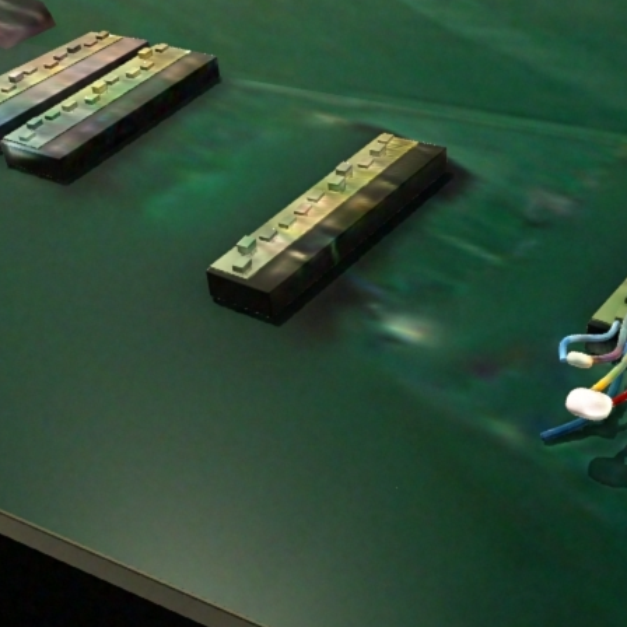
Of the long black bar @ column 73, row 140 and pixel column 284, row 298, the one sitting further away is the long black bar @ column 73, row 140.
Between pixel column 437, row 491 and pixel column 139, row 114, the nearer to the camera turns out to be pixel column 437, row 491.
In camera coordinates, pixel column 469, row 430 has a depth of 63.7 centimetres.
The scene depth at pixel column 567, row 21 is 114.6 centimetres.
